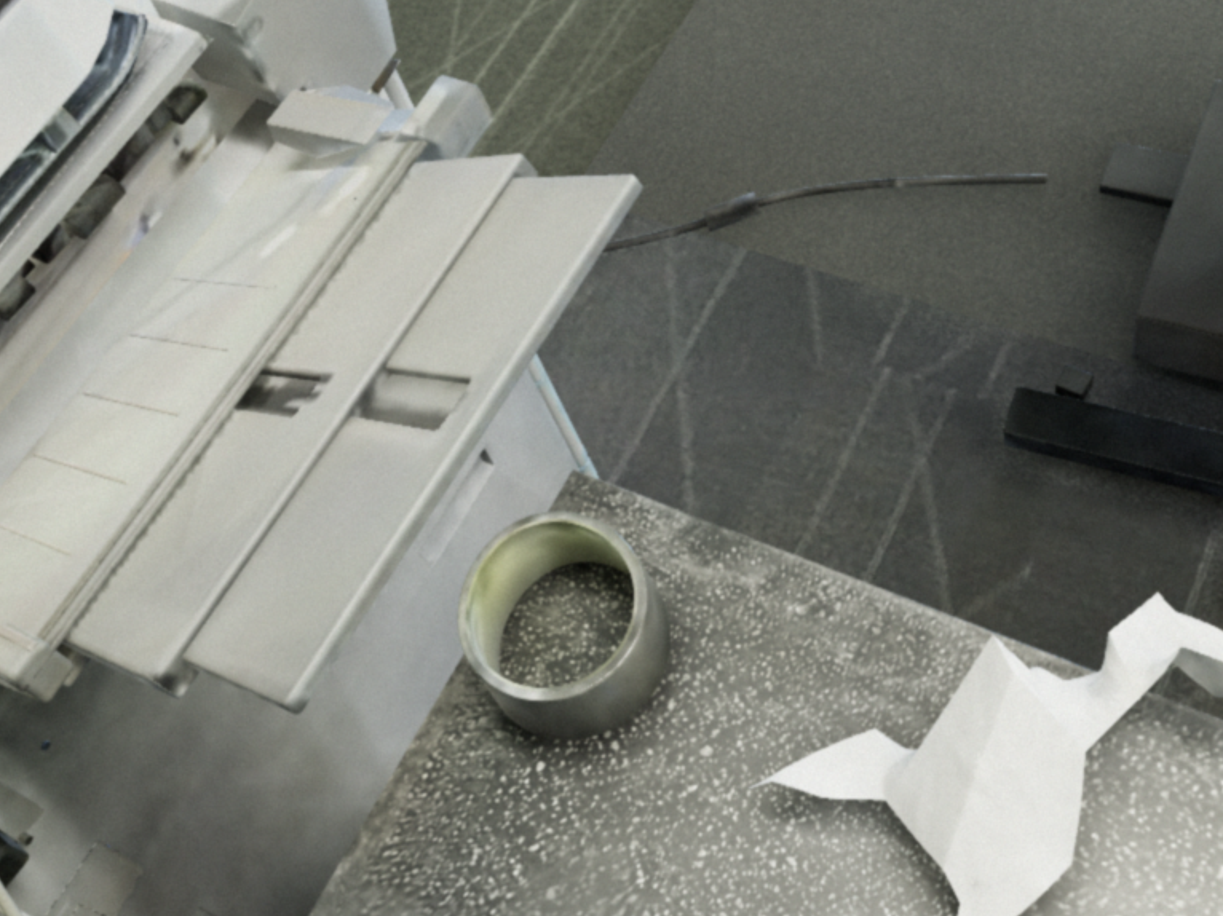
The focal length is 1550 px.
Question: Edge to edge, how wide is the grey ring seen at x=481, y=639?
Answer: roughly 8.1 centimetres

